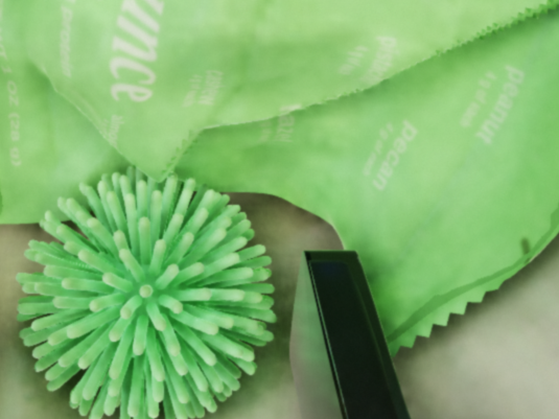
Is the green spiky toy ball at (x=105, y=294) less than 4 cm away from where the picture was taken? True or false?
false

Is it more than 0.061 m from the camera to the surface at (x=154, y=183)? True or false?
true

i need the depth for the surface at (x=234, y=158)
Around 9.8 cm.

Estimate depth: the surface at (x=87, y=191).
About 8.9 cm from the camera.

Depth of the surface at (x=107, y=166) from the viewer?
Approximately 9.8 cm.

